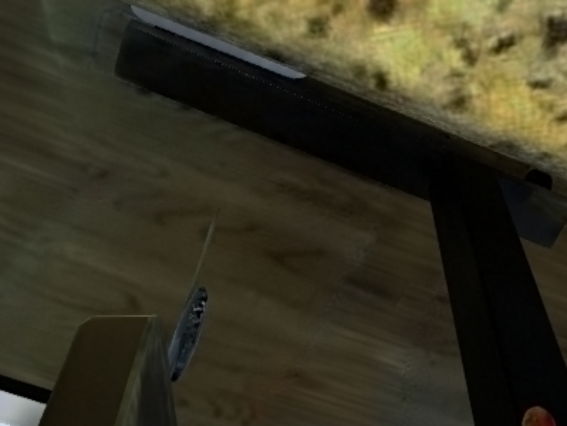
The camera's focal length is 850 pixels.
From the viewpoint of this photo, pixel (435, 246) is 134 centimetres away.
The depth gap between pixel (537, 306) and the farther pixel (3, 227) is 51 centimetres.
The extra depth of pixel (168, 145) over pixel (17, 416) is 85 centimetres.
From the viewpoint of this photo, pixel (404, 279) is 137 centimetres away.
